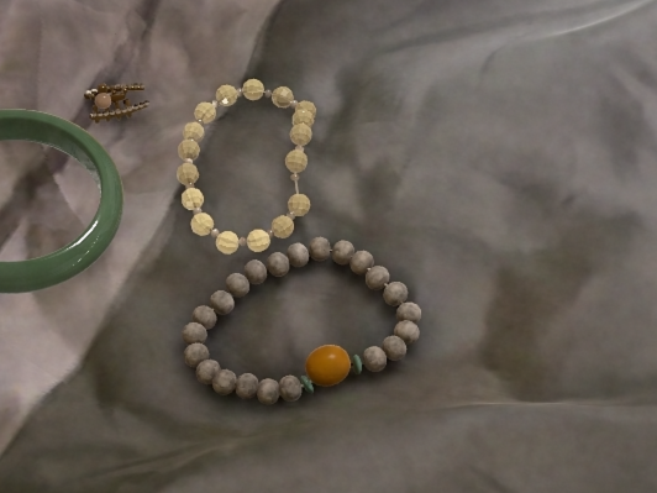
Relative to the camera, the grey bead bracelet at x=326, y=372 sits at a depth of 52.4 cm.
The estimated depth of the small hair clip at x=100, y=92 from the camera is 61.3 cm.
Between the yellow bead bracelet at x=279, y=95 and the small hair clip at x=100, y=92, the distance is 6.6 cm.
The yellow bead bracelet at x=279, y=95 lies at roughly 60.3 cm from the camera.
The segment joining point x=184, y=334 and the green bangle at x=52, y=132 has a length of 9.6 cm.
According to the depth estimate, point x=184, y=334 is 54.3 cm from the camera.
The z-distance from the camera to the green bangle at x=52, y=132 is 58.9 cm.
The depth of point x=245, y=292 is 55.5 cm.
